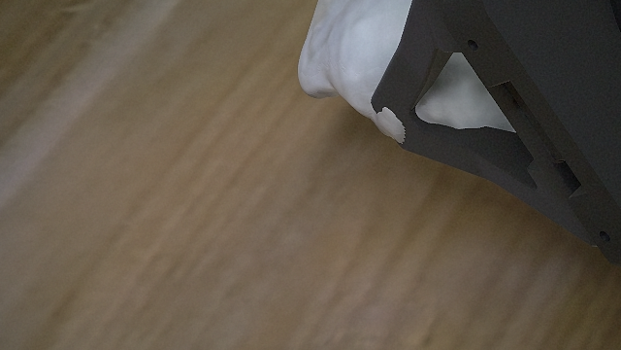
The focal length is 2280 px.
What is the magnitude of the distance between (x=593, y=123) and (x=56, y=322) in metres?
0.18

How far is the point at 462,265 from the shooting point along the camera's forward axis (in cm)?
56.0

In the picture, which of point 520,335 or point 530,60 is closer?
point 530,60

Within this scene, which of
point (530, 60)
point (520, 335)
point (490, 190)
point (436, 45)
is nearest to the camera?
point (530, 60)

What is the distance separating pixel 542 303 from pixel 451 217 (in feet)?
0.12

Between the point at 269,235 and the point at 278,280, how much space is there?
0.053 feet

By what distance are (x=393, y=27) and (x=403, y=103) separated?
20mm

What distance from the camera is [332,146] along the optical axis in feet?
1.96

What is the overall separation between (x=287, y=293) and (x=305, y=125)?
0.199 ft

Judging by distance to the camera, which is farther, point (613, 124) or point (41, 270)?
point (41, 270)

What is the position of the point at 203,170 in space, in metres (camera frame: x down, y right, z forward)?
(-0.001, -0.028, 0.595)

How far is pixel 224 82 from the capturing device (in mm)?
620

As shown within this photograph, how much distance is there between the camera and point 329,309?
0.55m

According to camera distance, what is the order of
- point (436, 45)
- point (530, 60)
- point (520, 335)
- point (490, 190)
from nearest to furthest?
point (530, 60)
point (436, 45)
point (520, 335)
point (490, 190)

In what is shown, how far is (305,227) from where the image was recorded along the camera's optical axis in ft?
1.89

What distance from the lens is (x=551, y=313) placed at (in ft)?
1.79

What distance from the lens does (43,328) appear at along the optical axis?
0.56 m

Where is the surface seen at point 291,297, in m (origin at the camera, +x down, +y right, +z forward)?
(0.030, -0.005, 0.559)

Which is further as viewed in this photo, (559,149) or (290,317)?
(290,317)

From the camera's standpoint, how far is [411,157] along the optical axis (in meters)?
0.59

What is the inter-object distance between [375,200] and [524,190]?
0.10m

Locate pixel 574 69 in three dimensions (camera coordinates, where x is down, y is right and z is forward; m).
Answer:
(-0.020, 0.049, 0.426)

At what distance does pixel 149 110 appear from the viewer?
61.4 cm
